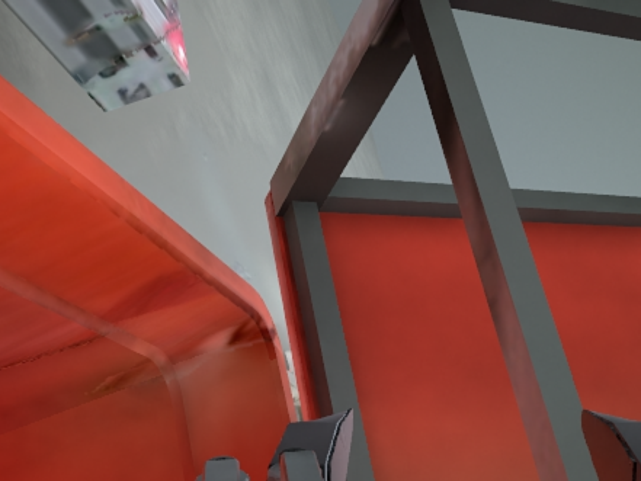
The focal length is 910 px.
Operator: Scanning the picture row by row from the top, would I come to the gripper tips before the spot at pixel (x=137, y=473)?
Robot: yes
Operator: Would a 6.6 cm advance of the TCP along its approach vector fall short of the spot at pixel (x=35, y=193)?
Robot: yes
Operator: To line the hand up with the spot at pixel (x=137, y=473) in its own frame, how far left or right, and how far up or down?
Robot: 19.4 cm to the left; 14.1 cm down
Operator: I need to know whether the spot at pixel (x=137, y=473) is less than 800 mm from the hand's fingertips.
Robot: yes
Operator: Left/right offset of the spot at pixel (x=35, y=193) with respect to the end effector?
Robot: 17.8 cm to the left
